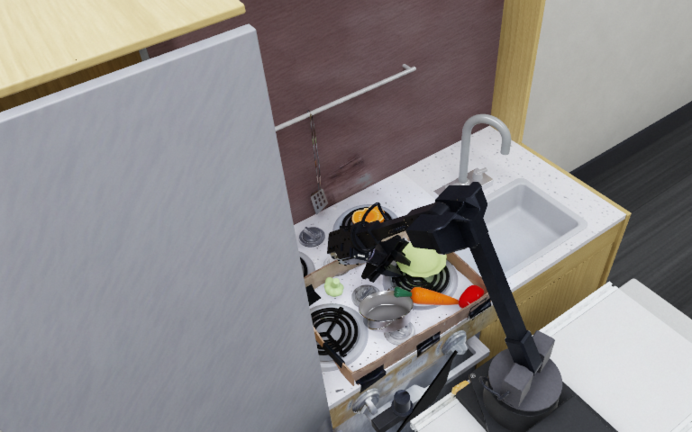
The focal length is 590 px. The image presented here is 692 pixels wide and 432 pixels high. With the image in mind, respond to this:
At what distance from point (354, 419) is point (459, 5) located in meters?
0.795

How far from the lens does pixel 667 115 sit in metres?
2.163

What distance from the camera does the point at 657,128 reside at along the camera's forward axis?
2151 millimetres

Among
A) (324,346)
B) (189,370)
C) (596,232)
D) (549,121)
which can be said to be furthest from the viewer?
(549,121)

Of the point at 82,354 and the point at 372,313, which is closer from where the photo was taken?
the point at 82,354

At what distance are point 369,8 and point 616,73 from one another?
109.5 cm

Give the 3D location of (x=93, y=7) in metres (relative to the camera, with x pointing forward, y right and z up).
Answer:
(0.475, -0.203, 0.167)

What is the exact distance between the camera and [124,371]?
1.965 ft

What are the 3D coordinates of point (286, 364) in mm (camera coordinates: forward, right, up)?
(760, -76, -190)

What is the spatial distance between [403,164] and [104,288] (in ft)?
2.901

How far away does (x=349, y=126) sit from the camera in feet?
3.804

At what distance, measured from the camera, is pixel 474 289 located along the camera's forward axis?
104.2cm

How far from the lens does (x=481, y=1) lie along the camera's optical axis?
1171 millimetres

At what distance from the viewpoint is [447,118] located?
131.7 cm

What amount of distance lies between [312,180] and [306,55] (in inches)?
10.64

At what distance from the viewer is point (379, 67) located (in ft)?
3.664

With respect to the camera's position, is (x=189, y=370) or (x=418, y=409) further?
(x=418, y=409)
